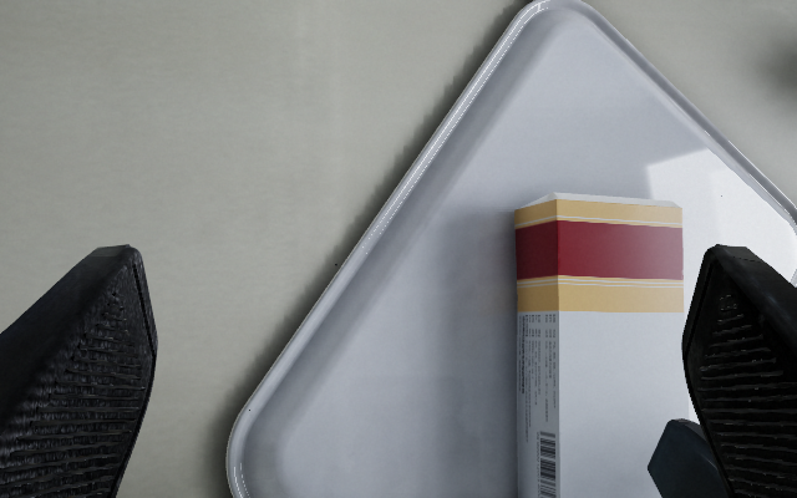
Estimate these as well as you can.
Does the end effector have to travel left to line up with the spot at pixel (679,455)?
no

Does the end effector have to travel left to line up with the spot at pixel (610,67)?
no

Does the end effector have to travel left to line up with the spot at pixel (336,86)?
yes

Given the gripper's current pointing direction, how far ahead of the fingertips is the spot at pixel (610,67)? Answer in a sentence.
The approach depth from the fingertips to the spot at pixel (610,67) is about 24.6 centimeters.

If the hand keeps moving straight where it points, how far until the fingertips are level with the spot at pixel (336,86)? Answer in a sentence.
Only counting the approach direction, the spot at pixel (336,86) is forward of the fingertip plane by 20.8 centimeters.

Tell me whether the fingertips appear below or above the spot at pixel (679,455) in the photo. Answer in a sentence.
The fingertips appear above the spot at pixel (679,455) in the photo.

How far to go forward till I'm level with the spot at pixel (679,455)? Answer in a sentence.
The forward distance from the fingertips along the approach axis to the spot at pixel (679,455) is 6.6 centimeters.

